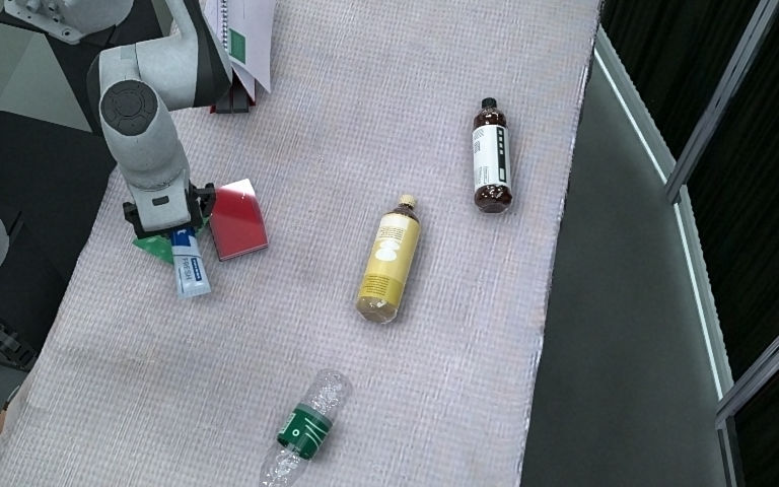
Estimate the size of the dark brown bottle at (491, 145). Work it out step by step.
Real size ≈ 17.9 cm
Edges: (490, 105), (493, 213)
Apparent size = √((493 - 490)² + (213 - 105)²) = 108 px
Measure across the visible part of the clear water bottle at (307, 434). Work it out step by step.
Real size ≈ 5.8 cm
Edges: (286, 421), (321, 443)
Apparent size = √((321 - 286)² + (443 - 421)²) = 41 px
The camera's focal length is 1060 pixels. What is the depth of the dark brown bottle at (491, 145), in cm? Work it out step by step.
Distance = focal length · real size / apparent size = 1060 · 17.9 / 108 = 175.7 cm
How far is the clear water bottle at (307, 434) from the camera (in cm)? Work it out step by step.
Distance = focal length · real size / apparent size = 1060 · 5.8 / 41 = 150.0 cm
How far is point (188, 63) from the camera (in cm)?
135.2
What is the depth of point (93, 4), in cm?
177.9
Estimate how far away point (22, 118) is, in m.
2.420
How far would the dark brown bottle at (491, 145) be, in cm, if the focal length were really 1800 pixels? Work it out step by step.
Distance = focal length · real size / apparent size = 1800 · 17.9 / 108 = 298.3 cm
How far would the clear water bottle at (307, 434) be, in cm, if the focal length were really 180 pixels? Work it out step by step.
Distance = focal length · real size / apparent size = 180 · 5.8 / 41 = 25.5 cm
